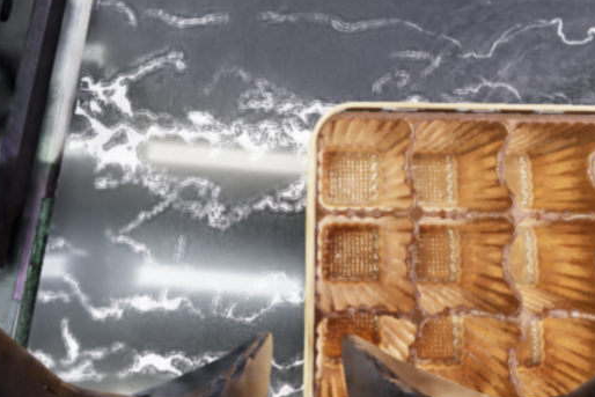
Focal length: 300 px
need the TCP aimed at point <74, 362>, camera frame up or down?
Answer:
down
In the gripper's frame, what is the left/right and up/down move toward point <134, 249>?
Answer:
4.1 inches left and 0.6 inches down
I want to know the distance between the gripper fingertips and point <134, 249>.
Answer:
about 4.9 inches
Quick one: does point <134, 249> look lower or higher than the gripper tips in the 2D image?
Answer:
higher
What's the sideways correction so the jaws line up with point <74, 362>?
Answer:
5.3 inches left
